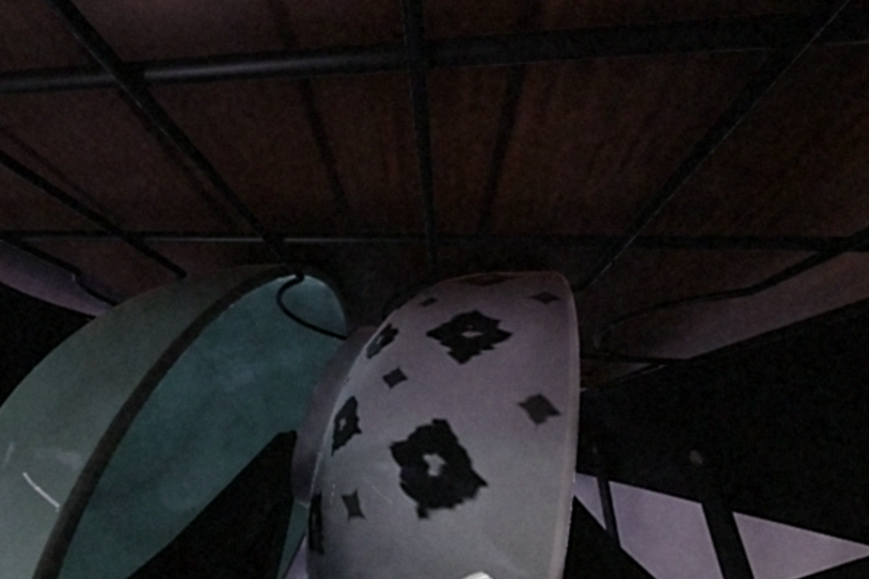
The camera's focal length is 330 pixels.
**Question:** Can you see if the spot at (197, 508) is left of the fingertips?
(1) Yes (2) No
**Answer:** 1

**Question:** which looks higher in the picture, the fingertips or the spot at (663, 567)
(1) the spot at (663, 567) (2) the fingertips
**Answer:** 2

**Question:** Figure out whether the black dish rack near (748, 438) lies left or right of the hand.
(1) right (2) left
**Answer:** 1

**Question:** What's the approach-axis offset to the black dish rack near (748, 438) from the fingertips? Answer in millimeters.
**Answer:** 11 millimeters

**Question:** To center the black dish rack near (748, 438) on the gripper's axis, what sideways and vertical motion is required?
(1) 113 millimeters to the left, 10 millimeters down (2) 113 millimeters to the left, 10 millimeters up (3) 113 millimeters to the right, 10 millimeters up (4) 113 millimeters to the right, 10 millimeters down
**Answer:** 4

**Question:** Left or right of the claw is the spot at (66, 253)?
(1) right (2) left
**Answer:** 2

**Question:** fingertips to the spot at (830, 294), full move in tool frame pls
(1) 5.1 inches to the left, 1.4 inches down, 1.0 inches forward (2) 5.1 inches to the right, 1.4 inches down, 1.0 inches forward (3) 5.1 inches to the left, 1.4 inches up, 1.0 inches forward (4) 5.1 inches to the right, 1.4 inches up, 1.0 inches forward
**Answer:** 4

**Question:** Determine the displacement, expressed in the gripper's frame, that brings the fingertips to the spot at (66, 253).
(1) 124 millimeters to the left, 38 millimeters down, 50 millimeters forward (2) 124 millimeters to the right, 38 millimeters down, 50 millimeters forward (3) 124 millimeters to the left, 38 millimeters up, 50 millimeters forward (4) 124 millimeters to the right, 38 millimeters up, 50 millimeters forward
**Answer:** 3

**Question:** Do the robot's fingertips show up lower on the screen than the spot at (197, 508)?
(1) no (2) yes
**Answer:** 1

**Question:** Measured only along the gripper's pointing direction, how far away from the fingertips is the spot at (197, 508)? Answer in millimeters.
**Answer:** 8 millimeters

